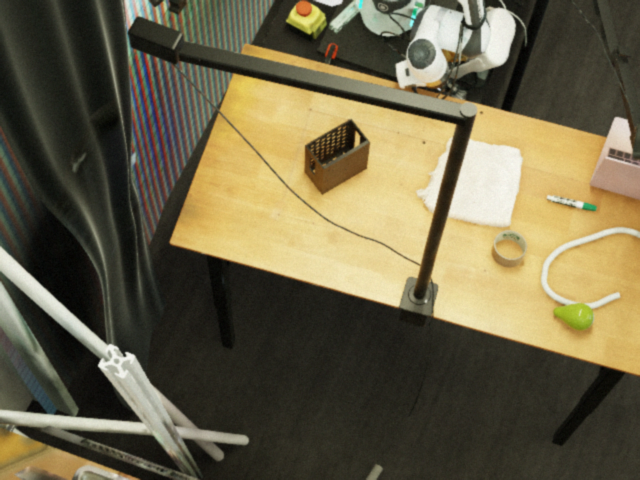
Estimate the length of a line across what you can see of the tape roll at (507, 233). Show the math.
Real size ≈ 8.8 cm
Edge pixels: (503, 266), (514, 232)
Apparent size = √((514 − 503)² + (266 − 232)²) = 36 px
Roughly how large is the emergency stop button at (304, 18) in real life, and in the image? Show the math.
Real size ≈ 9.9 cm
Edge pixels: (291, 11), (322, 29)
Apparent size = √((322 − 291)² + (29 − 11)²) = 36 px
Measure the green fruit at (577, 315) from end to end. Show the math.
Real size ≈ 7.3 cm
Edge pixels: (565, 306), (590, 325)
Apparent size = √((590 − 565)² + (325 − 306)²) = 31 px
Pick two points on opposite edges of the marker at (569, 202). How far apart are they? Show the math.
Real size ≈ 12.3 cm
Edge pixels: (547, 197), (596, 208)
Apparent size = √((596 − 547)² + (208 − 197)²) = 50 px
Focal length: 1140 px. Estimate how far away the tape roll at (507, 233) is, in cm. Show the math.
Depth = focal length × real size / apparent size = 1140 × 8.8 / 36 = 278.7 cm
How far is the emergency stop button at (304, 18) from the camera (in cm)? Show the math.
Depth = focal length × real size / apparent size = 1140 × 9.9 / 36 = 313.5 cm
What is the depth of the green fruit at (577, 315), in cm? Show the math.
Depth = focal length × real size / apparent size = 1140 × 7.3 / 31 = 268.5 cm
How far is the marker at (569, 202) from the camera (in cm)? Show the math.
Depth = focal length × real size / apparent size = 1140 × 12.3 / 50 = 280.4 cm
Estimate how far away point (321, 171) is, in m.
2.70
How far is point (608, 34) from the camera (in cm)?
264.1
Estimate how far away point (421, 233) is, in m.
2.77
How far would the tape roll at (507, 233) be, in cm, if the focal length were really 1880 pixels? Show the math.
Depth = focal length × real size / apparent size = 1880 × 8.8 / 36 = 459.6 cm
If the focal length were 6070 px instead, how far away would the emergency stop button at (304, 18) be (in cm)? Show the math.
Depth = focal length × real size / apparent size = 6070 × 9.9 / 36 = 1669.2 cm
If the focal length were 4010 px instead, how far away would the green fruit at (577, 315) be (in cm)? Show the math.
Depth = focal length × real size / apparent size = 4010 × 7.3 / 31 = 944.3 cm
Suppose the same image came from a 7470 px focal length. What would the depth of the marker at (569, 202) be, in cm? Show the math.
Depth = focal length × real size / apparent size = 7470 × 12.3 / 50 = 1837.6 cm
